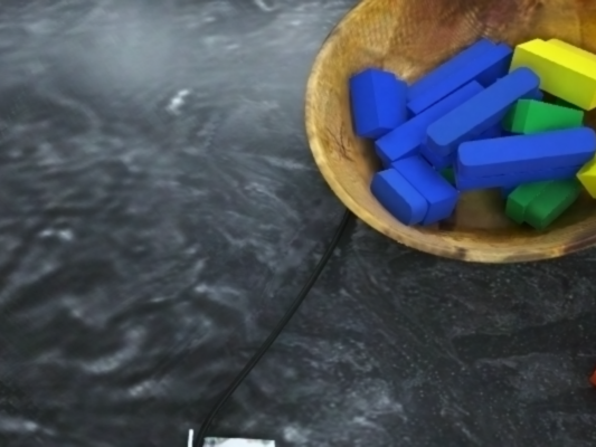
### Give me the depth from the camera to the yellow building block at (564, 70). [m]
That's 0.693m.

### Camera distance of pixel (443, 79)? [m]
The depth is 0.750m.

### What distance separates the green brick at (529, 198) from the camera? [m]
Somewhere near 0.669m.

